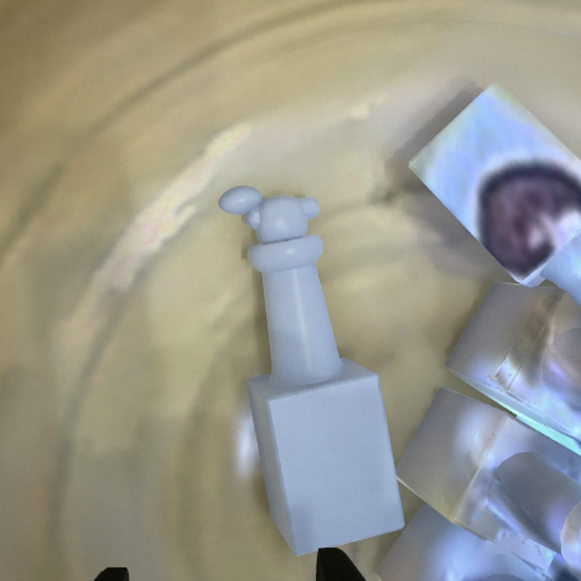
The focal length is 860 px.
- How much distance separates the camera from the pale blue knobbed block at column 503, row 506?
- 16.9 centimeters
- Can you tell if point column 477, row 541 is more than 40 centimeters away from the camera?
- no
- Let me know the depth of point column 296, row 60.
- 17.1 centimeters
